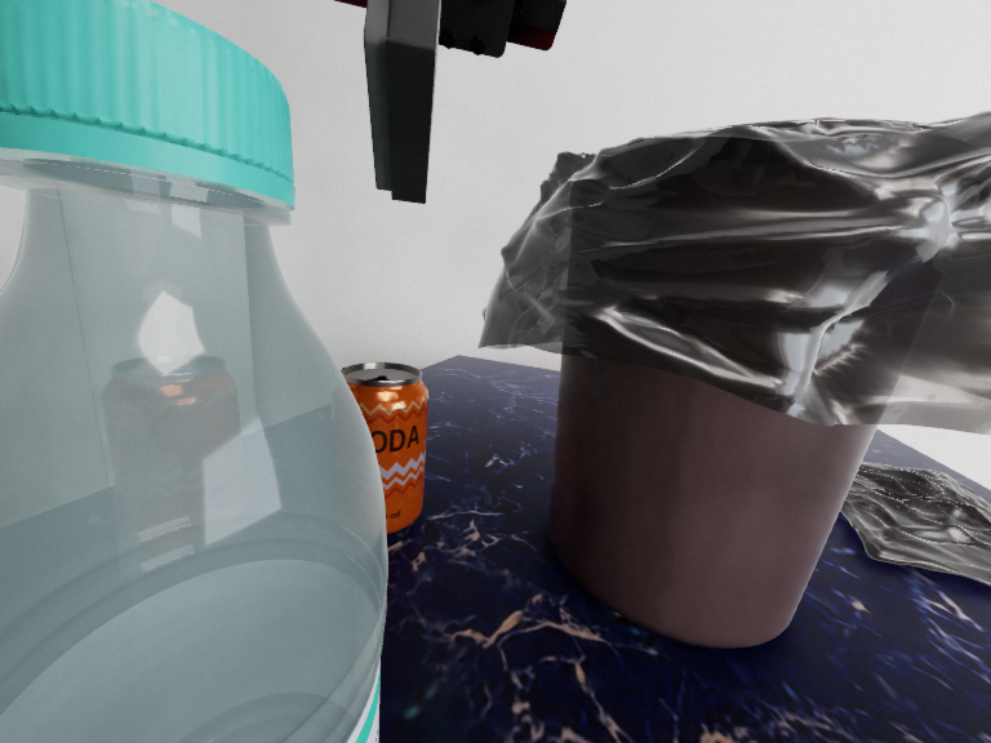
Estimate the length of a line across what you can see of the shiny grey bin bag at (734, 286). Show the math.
True span ≈ 9.0 cm
Opposite edges: (734, 125), (734, 394)
Apparent span = 394 − 125 = 269 px
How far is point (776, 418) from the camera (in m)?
0.164
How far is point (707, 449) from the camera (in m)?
0.175
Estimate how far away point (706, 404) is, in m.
0.171
